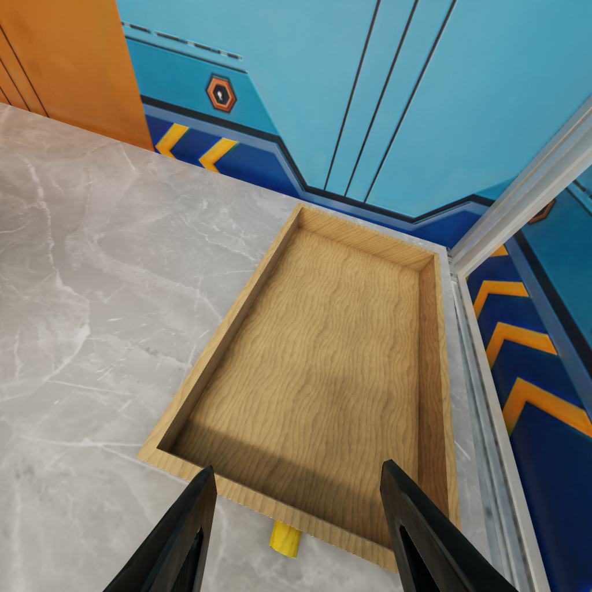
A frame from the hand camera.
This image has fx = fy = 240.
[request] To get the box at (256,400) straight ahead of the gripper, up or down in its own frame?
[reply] down
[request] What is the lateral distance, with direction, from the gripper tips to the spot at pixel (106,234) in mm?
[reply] 226 millimetres left
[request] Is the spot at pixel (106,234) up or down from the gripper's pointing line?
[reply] up
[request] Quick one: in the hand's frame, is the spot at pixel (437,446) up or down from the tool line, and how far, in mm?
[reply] 83 millimetres down
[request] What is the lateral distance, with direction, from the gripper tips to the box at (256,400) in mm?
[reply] 32 millimetres left
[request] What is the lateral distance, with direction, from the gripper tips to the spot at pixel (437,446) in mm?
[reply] 113 millimetres right
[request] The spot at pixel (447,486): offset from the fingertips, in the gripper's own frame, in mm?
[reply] 105 millimetres right, then 90 millimetres down, then 58 millimetres forward
